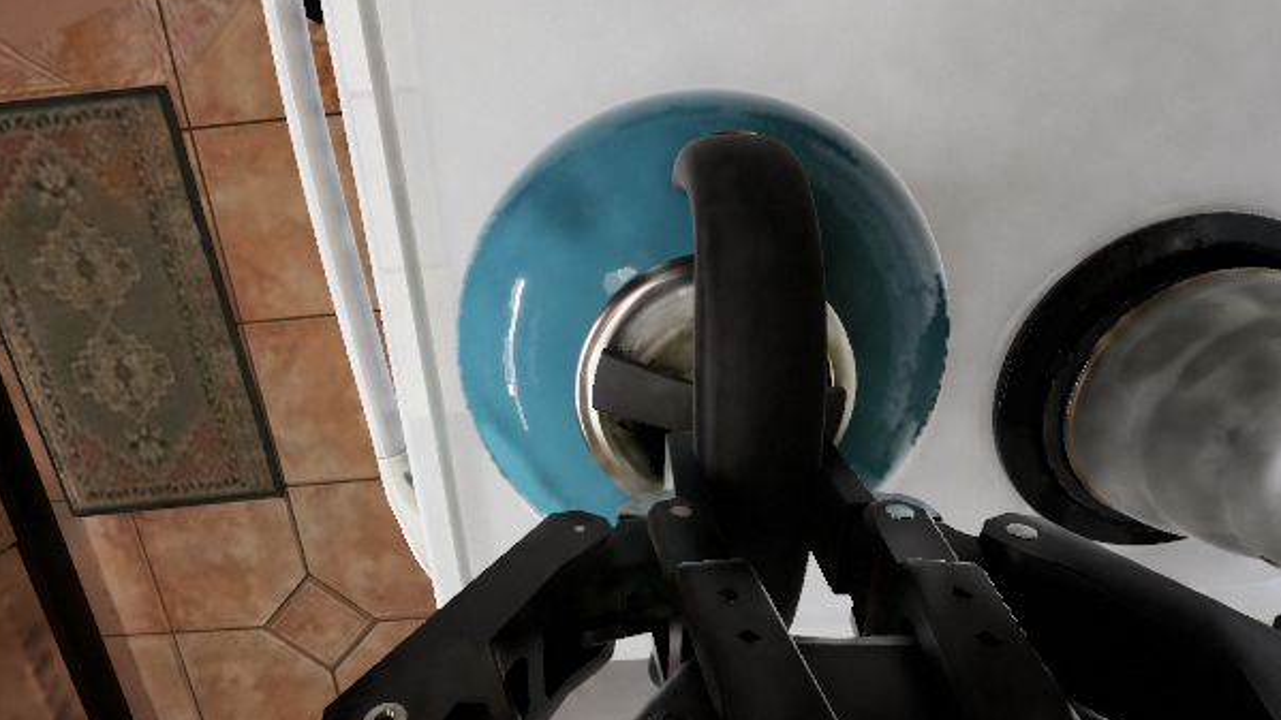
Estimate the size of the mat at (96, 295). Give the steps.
True size ≈ 79.8 cm
Opposite edges: (39, 98), (158, 508)
Apparent size = sqrt((158 - 39)^2 + (508 - 98)^2) = 427 px
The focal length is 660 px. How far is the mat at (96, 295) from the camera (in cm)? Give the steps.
Depth = focal length * true size / apparent size = 660 * 79.8 / 427 = 123.3 cm
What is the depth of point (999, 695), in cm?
7.4
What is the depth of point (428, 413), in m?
0.37
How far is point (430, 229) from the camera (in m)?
0.34
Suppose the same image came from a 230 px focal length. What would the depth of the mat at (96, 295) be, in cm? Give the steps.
Depth = focal length * true size / apparent size = 230 * 79.8 / 427 = 43.0 cm
